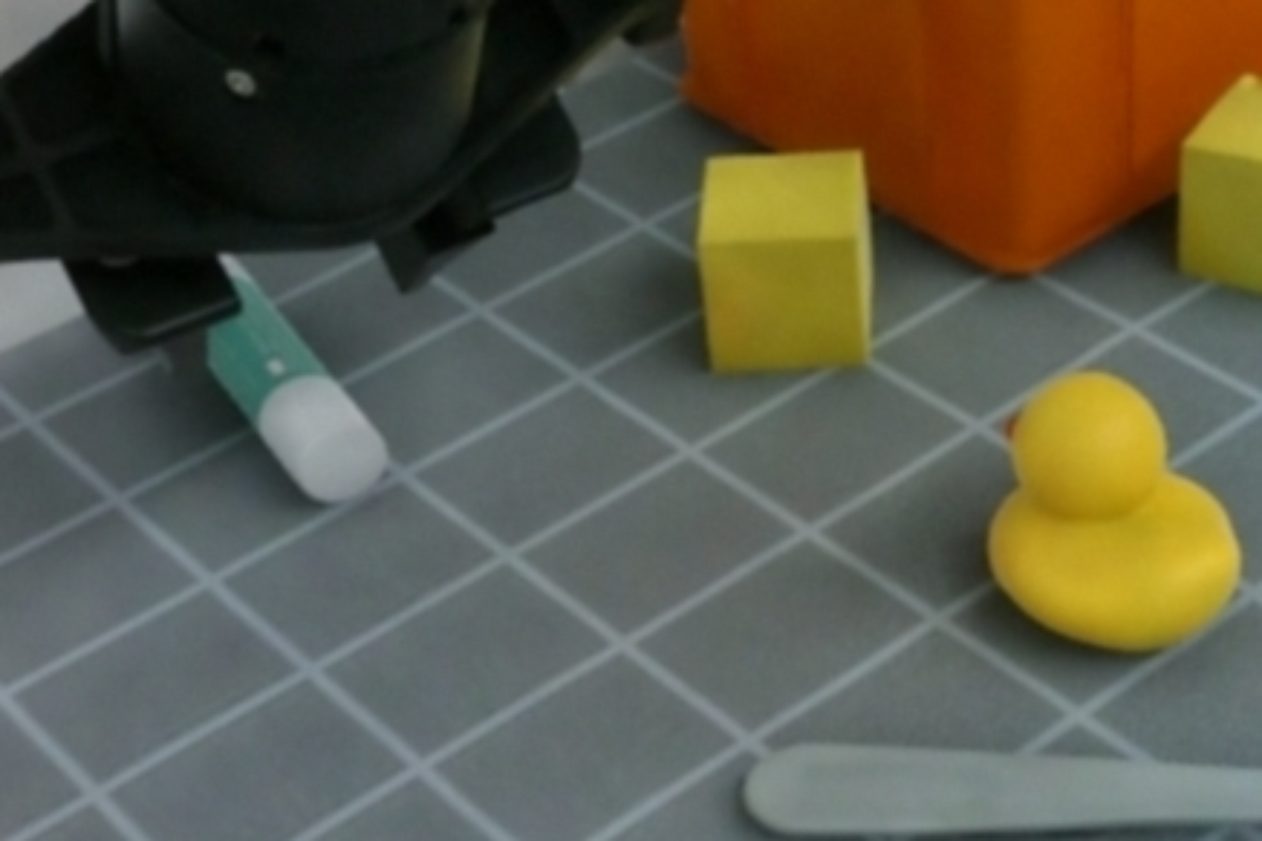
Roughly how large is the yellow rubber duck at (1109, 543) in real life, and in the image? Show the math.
Physical span ≈ 5.2 cm
Endpoints: (1018, 413), (1177, 641)
Span in pixels = √((1177 - 1018)² + (641 - 413)²) = 278 px
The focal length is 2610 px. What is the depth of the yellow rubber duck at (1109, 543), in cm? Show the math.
Depth = focal length · physical span / span in pixels = 2610 · 5.2 / 278 = 48.8 cm
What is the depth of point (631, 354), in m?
0.58
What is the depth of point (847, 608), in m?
0.51
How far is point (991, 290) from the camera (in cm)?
58.9
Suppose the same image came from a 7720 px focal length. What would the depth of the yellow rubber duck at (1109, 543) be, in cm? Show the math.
Depth = focal length · physical span / span in pixels = 7720 · 5.2 / 278 = 144.4 cm
